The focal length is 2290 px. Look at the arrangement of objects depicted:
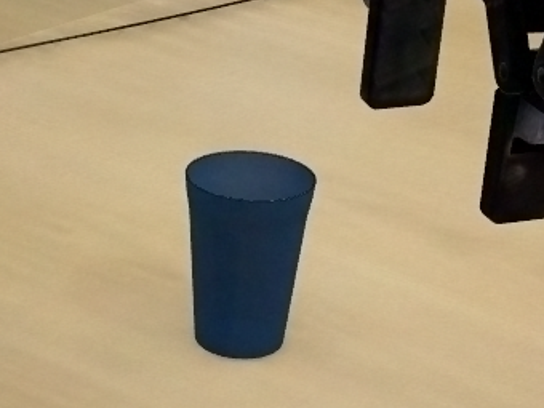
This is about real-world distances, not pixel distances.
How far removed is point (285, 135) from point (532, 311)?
0.352 meters

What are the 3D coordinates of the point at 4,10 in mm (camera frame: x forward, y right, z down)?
(2123, -250, -180)

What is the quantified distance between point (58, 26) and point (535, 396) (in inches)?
30.21

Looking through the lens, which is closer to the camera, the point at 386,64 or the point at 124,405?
the point at 386,64

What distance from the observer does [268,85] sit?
198.6cm

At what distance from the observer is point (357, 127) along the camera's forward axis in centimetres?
190.8

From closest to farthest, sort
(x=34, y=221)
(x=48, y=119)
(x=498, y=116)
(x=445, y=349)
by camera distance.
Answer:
(x=498, y=116) → (x=445, y=349) → (x=34, y=221) → (x=48, y=119)

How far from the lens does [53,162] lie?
70.43 inches

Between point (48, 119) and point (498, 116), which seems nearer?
point (498, 116)

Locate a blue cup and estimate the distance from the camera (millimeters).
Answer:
[240, 287], 1472 millimeters

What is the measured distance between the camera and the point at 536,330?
1.572m

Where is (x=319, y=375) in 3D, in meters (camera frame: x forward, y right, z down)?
(1.487, 0.031, 0.111)

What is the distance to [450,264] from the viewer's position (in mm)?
1663

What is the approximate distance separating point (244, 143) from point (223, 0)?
1.222 ft

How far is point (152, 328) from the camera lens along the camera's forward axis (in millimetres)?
1532

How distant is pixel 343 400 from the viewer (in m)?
1.457

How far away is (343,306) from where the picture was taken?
62.41 inches

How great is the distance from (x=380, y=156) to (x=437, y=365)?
1.212 ft
